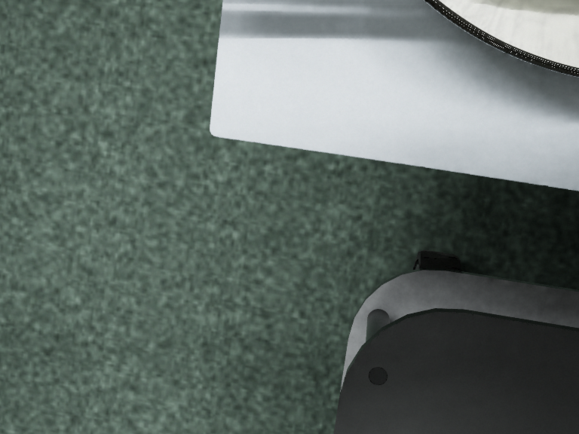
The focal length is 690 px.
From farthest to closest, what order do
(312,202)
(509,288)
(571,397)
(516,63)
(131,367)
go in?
(131,367), (312,202), (509,288), (571,397), (516,63)

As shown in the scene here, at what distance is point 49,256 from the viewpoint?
92.0cm

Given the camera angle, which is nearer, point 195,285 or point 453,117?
point 453,117

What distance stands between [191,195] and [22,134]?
0.24 meters

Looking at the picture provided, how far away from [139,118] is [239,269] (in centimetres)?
23.0

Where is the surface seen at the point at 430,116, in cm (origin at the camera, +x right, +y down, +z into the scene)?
(4.3, -3.1, 21.1)

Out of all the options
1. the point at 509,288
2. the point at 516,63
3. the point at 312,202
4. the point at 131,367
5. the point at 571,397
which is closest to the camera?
the point at 516,63

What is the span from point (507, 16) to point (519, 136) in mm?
40

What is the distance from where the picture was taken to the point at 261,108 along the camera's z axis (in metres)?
0.22

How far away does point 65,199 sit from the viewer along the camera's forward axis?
90.9cm

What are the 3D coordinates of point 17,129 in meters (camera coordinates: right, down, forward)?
(-0.352, -0.114, 0.906)

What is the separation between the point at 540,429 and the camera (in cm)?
46.1

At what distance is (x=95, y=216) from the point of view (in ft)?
2.97

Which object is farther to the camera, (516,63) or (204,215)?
(204,215)

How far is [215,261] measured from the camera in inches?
35.14

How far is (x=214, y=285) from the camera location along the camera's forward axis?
0.90 metres

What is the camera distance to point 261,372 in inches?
35.51

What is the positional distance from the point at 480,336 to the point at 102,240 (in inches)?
23.01

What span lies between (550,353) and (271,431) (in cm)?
53.1

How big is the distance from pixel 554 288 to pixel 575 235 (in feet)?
0.89

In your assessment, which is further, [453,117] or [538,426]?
[538,426]

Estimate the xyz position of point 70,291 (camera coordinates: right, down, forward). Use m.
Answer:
(-0.290, 0.099, 0.922)

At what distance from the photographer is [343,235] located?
2.847 feet
